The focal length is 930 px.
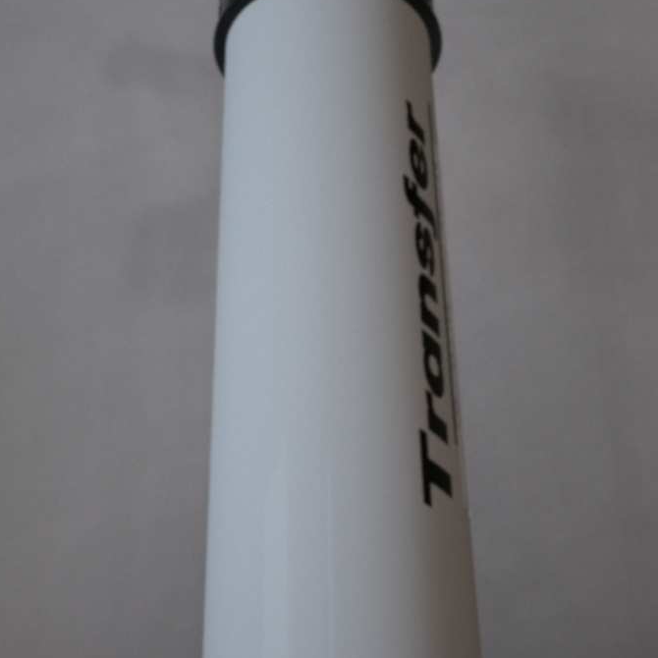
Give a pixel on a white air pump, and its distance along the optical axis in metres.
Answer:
(310,5), 0.141 metres

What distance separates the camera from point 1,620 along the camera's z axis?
16.3 centimetres

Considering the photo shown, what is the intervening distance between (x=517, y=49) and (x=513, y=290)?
72 mm

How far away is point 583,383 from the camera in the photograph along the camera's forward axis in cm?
20.0

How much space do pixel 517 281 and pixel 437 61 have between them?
65 millimetres

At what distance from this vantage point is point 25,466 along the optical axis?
6.90 inches

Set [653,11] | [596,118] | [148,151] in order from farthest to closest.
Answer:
1. [653,11]
2. [596,118]
3. [148,151]

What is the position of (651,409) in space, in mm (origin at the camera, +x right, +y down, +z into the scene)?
(69, 17, 200)

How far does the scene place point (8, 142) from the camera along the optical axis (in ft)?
0.674

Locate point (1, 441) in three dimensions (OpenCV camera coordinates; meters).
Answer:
(-0.062, 0.021, 0.177)

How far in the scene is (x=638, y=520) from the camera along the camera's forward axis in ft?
0.618

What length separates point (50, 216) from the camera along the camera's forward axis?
0.199 metres

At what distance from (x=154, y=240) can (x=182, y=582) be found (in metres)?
0.072

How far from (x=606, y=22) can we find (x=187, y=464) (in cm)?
16.5

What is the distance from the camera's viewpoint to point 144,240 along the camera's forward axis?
200 mm

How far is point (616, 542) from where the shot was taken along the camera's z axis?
18.6 cm

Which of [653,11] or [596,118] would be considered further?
[653,11]
